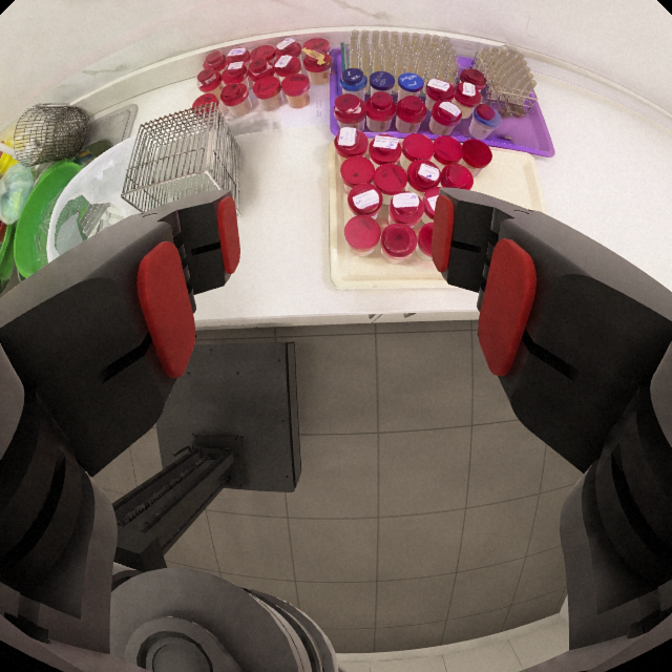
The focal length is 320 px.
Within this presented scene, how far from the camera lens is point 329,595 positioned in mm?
1391

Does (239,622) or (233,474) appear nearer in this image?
(239,622)

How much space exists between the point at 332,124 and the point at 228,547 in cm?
189.2

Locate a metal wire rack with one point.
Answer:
(234, 182)

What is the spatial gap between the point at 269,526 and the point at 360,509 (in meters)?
0.479

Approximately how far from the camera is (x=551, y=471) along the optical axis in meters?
1.349

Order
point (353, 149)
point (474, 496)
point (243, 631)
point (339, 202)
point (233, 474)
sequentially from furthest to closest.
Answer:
point (474, 496) → point (233, 474) → point (339, 202) → point (353, 149) → point (243, 631)

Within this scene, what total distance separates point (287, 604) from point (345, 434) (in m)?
1.318

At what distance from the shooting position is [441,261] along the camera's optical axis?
0.134m

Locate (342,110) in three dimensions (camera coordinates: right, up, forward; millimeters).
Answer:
(11, 371, 438)

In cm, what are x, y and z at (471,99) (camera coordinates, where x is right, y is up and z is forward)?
(25.2, 44.0, 44.3)

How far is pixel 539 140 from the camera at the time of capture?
1.598ft

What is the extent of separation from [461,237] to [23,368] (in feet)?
0.472

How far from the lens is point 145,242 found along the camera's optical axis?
0.067m

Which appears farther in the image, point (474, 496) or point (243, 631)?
point (474, 496)

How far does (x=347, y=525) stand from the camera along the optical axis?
1396mm

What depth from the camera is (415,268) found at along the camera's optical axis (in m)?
0.500

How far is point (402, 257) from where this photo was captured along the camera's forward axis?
17.51 inches

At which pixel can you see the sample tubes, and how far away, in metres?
(441, 53), 0.410 metres
